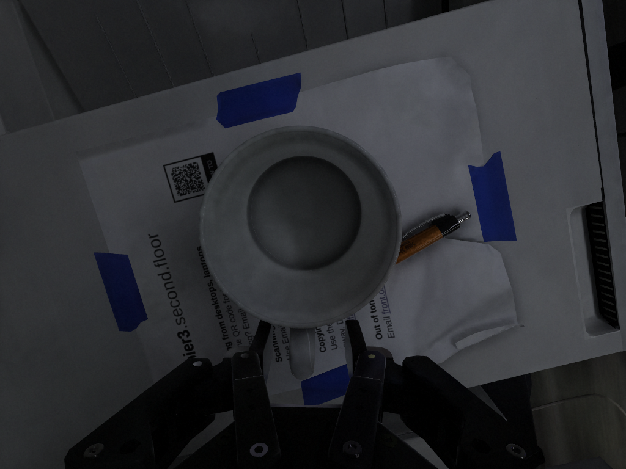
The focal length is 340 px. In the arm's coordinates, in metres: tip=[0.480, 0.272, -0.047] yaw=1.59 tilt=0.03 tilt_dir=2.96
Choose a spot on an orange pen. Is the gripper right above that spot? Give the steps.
Orange pen: pixel (417, 242)
Where the gripper would land: (309, 321)
Offset right in the picture ≈ 0.075 m
Offset up in the picture ≈ 0.046 m
Picture right, in the arm's axes = (cos(yaw), sin(yaw)) = (cos(1.59), sin(1.59)) = (-0.019, 1.000)
Picture up, in the arm's axes = (-sin(yaw), cos(yaw)) = (-1.000, -0.019)
Move = offset right * picture right + offset up * picture up = 0.075 * (-0.019, 1.000) + 0.046 * (-1.000, -0.019) = (-0.047, 0.074) m
Goal = tip + move = (0.480, 0.272) + (-0.047, 0.074) = (0.433, 0.346) m
Length of the move = sqrt((-0.047)^2 + 0.074^2) = 0.088 m
Lined up (within 0.02 m)? 0.088 >= 0.02, so no
